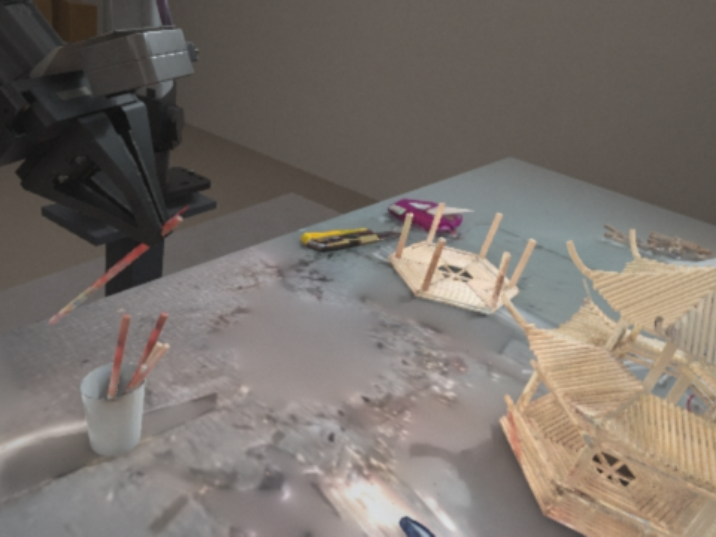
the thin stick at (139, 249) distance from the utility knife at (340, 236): 46.8 cm
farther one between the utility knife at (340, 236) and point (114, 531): the utility knife at (340, 236)
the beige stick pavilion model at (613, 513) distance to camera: 41.7 cm
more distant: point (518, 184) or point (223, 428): point (518, 184)
